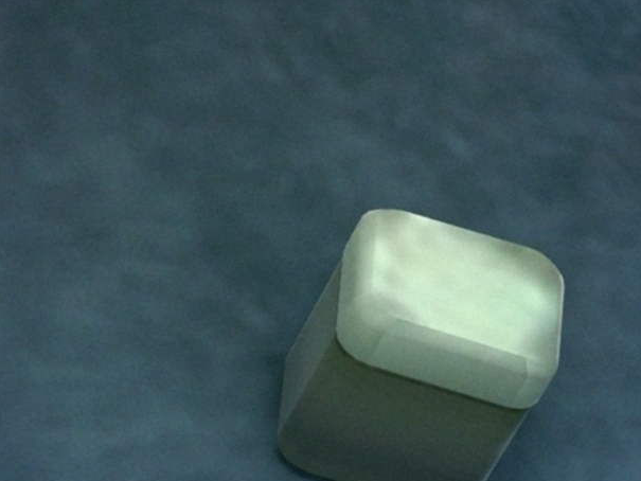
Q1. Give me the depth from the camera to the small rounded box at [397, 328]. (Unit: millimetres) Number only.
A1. 503

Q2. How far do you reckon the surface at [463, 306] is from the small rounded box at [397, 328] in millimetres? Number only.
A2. 12

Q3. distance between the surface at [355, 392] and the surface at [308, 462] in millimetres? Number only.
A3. 15

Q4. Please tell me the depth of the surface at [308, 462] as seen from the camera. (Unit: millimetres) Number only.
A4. 520

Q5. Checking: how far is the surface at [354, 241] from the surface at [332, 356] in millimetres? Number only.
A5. 18

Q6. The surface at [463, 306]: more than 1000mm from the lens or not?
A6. no

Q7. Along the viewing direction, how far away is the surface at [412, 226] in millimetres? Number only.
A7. 518

